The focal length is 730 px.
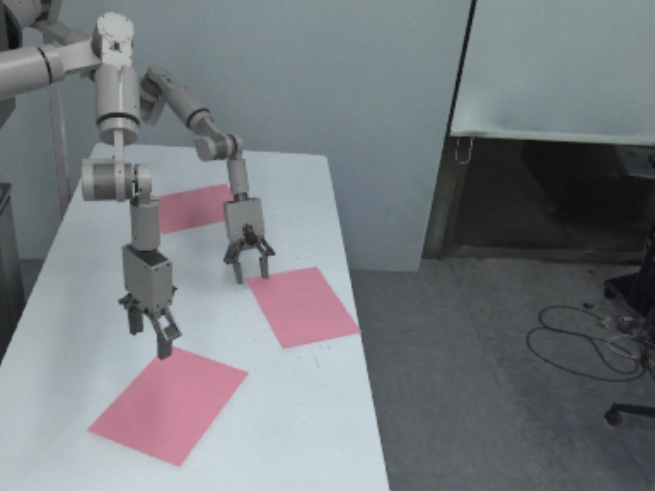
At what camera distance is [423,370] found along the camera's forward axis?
291.6 cm

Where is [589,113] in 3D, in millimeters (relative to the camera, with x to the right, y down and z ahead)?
(1128, -569, 3125)

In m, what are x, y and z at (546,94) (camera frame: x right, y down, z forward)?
(0.923, -0.636, 3.060)

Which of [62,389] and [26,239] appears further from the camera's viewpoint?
[26,239]

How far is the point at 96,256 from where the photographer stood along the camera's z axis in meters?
1.98

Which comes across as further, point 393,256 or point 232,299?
point 393,256

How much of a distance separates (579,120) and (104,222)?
205.6 cm

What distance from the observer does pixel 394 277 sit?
135.93 inches

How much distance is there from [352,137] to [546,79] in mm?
844

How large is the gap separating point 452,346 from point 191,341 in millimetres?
1583

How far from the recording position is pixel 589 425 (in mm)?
2747

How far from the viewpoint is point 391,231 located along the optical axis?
132.59 inches

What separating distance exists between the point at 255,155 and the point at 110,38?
1.33 metres

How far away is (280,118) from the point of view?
3023 mm

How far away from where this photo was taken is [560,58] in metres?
2.98

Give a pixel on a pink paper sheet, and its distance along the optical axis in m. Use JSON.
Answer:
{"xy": [156, 430], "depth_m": 1.492}

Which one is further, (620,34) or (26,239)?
(26,239)

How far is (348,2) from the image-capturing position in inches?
109.88
